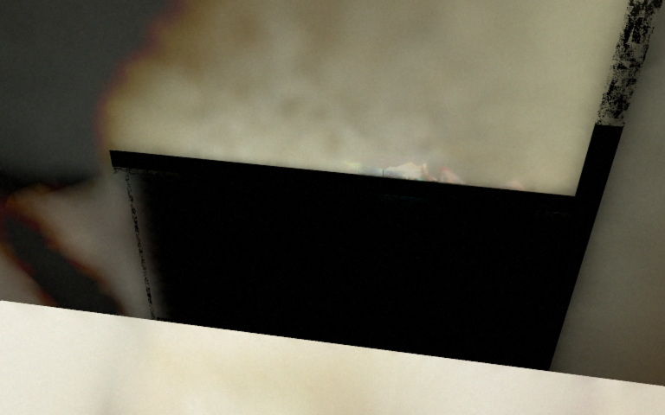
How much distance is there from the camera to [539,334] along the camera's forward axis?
325.1 centimetres

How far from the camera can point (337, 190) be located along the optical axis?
295.3cm

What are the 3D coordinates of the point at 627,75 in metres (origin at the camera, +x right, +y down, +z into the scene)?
(1.082, -0.484, 2.462)

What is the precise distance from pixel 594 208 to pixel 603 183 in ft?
0.416

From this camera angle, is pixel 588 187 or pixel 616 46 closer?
pixel 616 46

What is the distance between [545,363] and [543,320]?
29.8cm

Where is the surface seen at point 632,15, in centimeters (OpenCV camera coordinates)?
(104.6, -66.8, 233.9)

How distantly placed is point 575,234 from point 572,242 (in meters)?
0.043

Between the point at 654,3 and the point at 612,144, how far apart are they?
0.557 meters

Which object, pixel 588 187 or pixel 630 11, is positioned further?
pixel 588 187

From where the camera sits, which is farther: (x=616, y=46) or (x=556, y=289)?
(x=556, y=289)

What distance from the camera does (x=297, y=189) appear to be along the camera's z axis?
2.983 m

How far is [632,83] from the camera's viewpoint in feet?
8.122

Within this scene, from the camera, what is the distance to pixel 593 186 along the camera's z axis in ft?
9.002

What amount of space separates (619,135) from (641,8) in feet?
1.634

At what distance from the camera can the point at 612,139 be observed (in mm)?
2614

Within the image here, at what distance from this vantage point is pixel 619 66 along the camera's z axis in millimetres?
2446

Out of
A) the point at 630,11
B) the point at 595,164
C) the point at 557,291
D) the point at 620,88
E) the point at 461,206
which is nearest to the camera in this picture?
the point at 630,11

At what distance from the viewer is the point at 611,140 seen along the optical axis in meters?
2.616

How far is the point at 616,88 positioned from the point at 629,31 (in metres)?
0.219

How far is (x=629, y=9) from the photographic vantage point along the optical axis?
7.635ft

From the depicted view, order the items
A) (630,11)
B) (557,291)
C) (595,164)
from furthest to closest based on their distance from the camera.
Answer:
(557,291) > (595,164) > (630,11)

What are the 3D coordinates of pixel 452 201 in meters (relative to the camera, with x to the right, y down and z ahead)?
(0.517, -0.024, 2.894)
